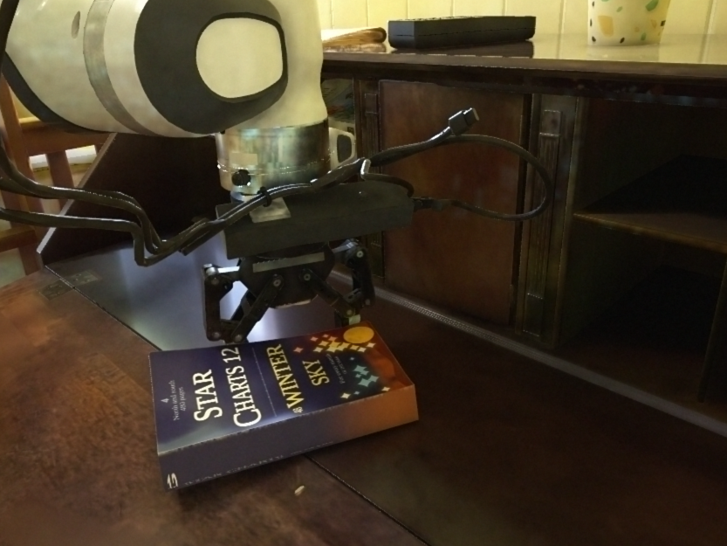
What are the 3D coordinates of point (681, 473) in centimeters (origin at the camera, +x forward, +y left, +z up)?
(40.5, -21.6, -13.6)

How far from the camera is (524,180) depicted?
2.600 ft

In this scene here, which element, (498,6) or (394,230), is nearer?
(394,230)

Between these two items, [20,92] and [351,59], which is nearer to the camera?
[20,92]

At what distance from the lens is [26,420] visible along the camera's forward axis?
51.8cm

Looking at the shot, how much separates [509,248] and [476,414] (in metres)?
0.16

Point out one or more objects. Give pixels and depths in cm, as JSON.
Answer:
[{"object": "black remote control", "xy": [489, 26], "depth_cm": 60.0}, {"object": "paperback book", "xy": [359, 374], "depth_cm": 47.6}]

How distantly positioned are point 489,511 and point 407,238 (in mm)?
311

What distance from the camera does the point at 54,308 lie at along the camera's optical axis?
26.96 inches

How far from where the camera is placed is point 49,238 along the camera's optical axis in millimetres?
790

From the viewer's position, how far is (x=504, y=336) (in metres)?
0.57

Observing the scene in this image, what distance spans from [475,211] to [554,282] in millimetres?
116

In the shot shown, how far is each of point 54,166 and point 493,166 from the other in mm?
1037

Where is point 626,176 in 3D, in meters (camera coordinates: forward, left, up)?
(0.548, -0.241, 0.088)

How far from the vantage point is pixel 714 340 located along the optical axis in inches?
17.36

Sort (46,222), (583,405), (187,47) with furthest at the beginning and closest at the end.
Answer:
(583,405) > (187,47) > (46,222)

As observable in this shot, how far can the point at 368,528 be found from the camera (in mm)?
377

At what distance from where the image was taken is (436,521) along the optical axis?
377mm
